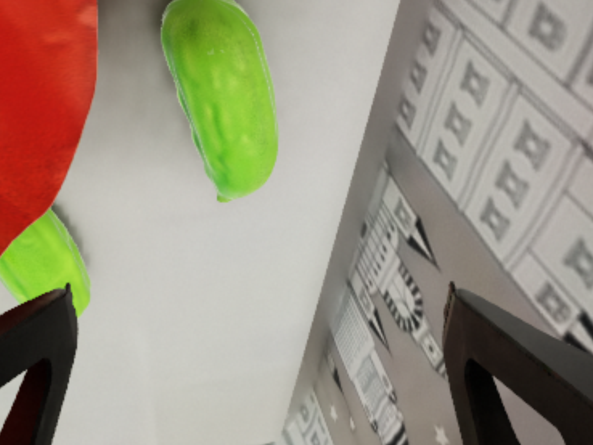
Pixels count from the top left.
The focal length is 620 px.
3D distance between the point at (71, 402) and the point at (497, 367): 490 millimetres
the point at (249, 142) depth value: 307 millimetres
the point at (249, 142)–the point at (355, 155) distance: 116 millimetres
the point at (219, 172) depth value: 327 millimetres
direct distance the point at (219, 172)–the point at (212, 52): 77 millimetres
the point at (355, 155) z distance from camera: 406 millimetres
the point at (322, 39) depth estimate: 332 millimetres
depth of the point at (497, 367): 117 millimetres
